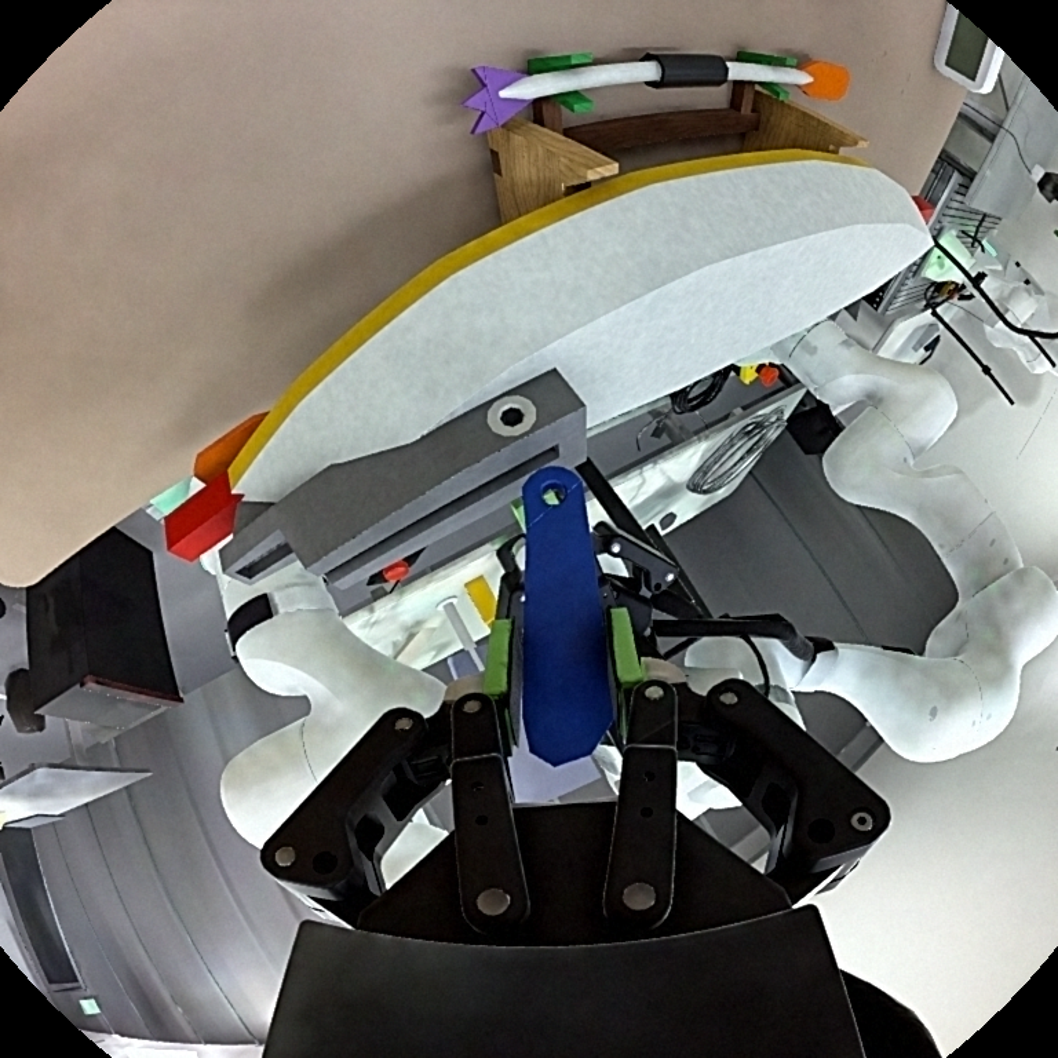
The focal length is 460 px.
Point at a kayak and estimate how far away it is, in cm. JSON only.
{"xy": [686, 241], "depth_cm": 16.6}
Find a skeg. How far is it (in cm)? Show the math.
Pixel: (571, 586)
Edge pixels: (523, 619), (601, 610)
Span in pixels = √((601 - 523)² + (619 - 610)²) = 79 px
Actual span ≈ 2.8 cm
Distance = focal length · actual span / span in pixels = 460 · 2.8 / 79 = 16.3 cm
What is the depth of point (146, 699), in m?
1.007
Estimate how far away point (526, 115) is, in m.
0.190
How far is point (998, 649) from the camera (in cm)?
31.3
